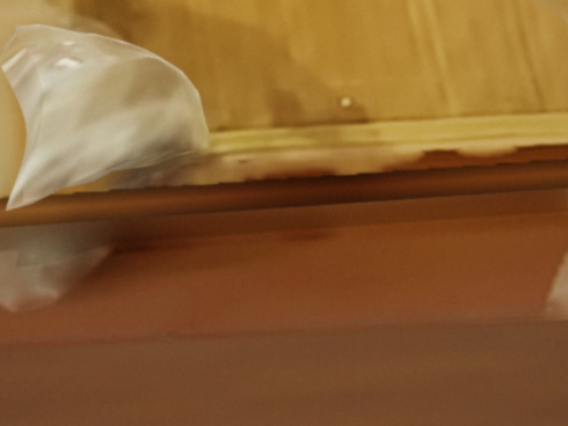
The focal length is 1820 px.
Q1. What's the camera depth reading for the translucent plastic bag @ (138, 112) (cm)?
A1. Maybe 68.2 cm.

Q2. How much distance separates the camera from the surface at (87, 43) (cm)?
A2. Close to 70.7 cm.

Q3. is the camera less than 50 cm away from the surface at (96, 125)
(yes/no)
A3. No

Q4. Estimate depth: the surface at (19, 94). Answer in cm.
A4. That's 70.3 cm.

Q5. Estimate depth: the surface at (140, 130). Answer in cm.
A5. Looks like 68.1 cm.

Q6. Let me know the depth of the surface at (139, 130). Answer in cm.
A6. 68.1 cm, roughly.

